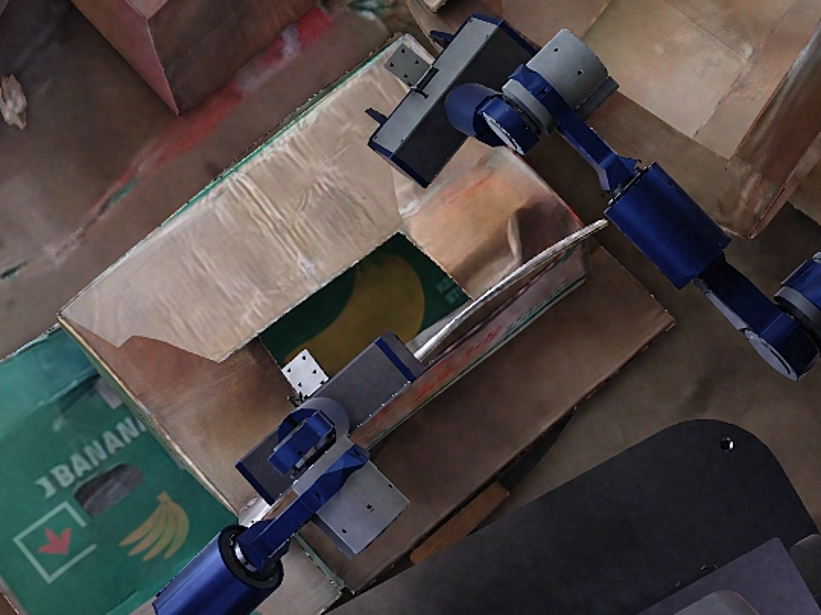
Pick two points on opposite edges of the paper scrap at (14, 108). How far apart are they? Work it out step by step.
Physical size ≈ 5.8 cm
Endpoints: (3, 76), (21, 128)
Size in the image = sqrt((21 - 3)^2 + (128 - 76)^2) = 55 px
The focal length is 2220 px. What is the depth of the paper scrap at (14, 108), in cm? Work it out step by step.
Distance from the camera = focal length * physical size / size in the image = 2220 * 5.8 / 55 = 234.1 cm
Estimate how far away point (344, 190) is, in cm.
208.9
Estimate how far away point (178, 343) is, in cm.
204.6
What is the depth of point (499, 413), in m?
2.235
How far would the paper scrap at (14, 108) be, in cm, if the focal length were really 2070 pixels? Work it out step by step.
Distance from the camera = focal length * physical size / size in the image = 2070 * 5.8 / 55 = 218.3 cm
